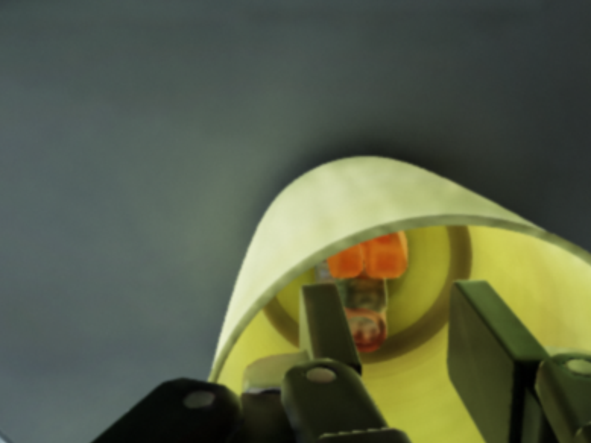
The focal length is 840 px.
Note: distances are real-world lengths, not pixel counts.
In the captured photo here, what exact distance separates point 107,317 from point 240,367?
2.02 inches

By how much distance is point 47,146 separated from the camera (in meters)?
0.203

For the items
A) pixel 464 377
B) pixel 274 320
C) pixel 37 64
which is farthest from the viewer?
pixel 274 320

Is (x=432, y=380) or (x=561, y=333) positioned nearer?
(x=561, y=333)

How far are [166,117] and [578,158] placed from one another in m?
0.102

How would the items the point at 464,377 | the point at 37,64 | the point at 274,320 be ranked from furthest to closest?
the point at 274,320 → the point at 37,64 → the point at 464,377

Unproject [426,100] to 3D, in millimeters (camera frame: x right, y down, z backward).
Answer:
(31, -29, -207)

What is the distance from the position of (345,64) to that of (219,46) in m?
0.030

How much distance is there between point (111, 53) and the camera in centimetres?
19.8

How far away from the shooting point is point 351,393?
0.119 meters

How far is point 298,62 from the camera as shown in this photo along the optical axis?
202 mm

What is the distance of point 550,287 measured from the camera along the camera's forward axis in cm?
17.5

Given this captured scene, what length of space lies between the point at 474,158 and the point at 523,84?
21mm

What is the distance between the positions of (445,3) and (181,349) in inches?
4.30

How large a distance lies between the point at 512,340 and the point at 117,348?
11.5 cm

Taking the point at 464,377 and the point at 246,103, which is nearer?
the point at 464,377

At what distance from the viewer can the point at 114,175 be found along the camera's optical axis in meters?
0.206

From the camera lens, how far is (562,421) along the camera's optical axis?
4.55 inches

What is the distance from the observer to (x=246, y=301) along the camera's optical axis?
13.7cm

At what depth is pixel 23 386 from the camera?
0.222m

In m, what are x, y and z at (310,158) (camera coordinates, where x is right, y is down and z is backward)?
(0.004, -0.016, -0.209)

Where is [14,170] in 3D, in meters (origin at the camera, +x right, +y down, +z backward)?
(-0.069, -0.013, -0.204)

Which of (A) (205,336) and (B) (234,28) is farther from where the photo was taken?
(A) (205,336)
